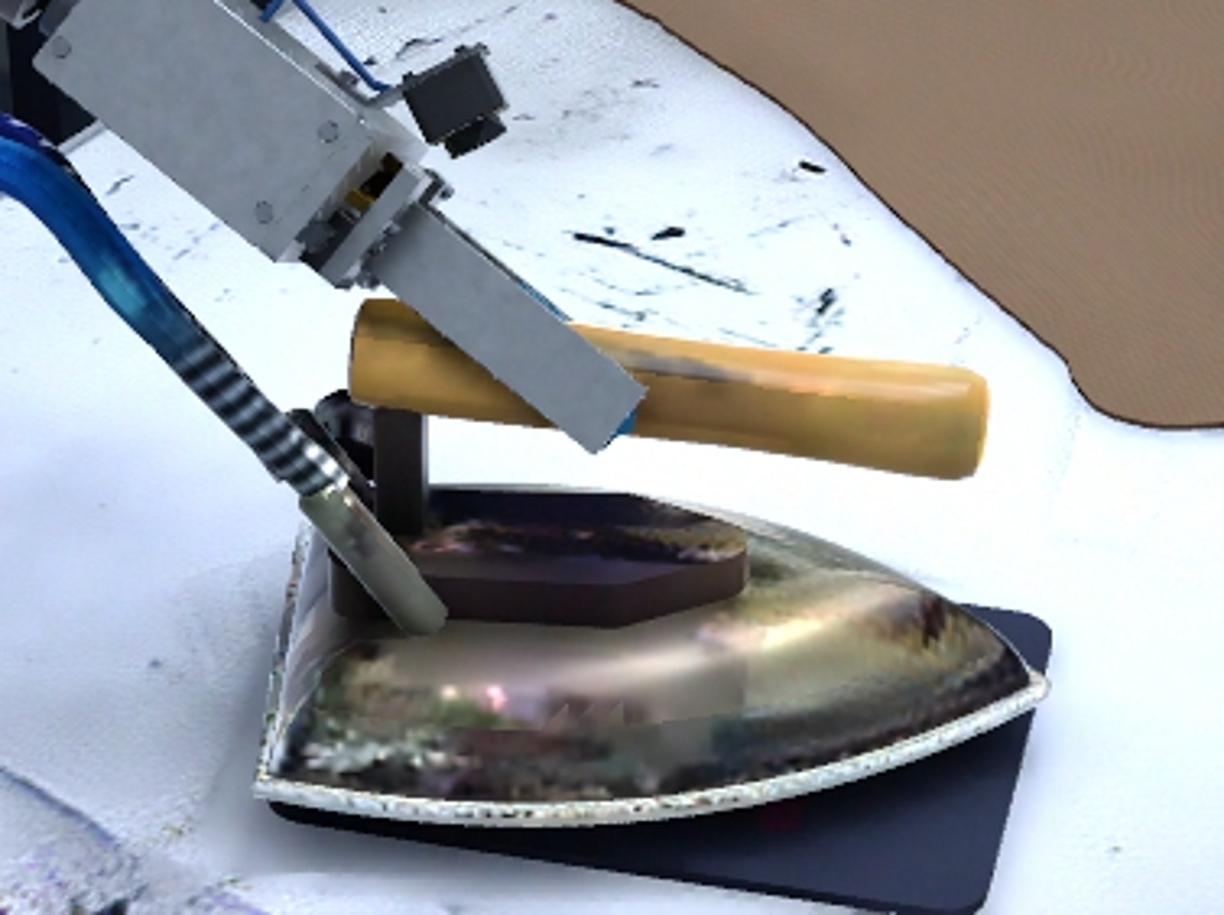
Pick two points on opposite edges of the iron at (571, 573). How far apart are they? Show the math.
Physical size: about 19.2 cm
Edges: (295, 550), (963, 608)
Size in pixels = sqrt((963 - 295)^2 + (608 - 550)^2) = 671 px
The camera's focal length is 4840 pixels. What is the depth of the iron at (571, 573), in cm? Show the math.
Distance = focal length * physical size / size in pixels = 4840 * 19.2 / 671 = 138.5 cm
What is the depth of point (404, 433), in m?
1.313
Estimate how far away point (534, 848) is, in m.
1.316
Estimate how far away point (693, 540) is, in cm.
132.6
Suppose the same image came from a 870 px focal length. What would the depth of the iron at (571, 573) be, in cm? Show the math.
Distance = focal length * physical size / size in pixels = 870 * 19.2 / 671 = 24.9 cm
